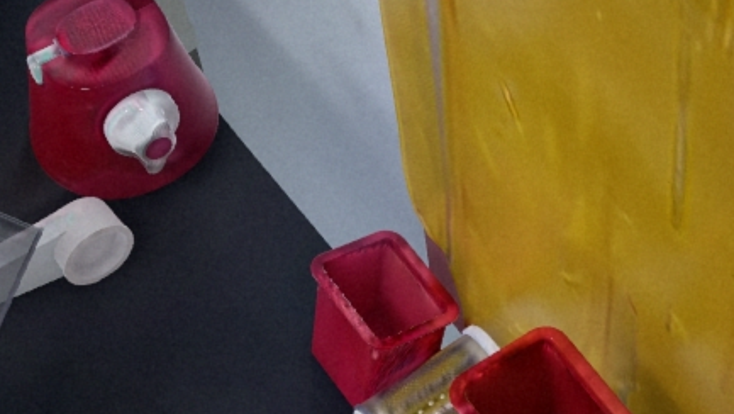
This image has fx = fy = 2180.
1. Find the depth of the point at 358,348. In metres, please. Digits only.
1.138
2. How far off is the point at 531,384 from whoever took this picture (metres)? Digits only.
0.934
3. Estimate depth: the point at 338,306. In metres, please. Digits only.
1.129
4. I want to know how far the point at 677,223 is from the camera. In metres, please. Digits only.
0.841
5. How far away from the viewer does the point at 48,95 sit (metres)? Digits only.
1.231
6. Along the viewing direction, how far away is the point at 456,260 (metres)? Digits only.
1.138
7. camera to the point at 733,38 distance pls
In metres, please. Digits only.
0.715
